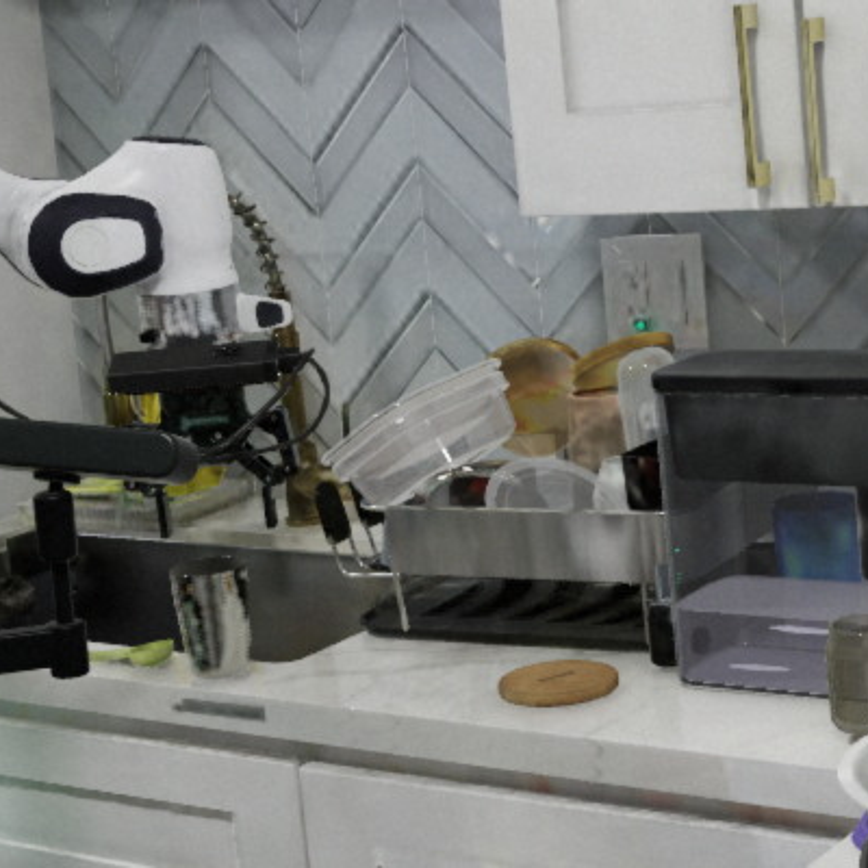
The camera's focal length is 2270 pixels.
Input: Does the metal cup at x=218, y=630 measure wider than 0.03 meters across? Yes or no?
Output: Yes
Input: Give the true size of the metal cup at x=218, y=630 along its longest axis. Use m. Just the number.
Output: 0.11
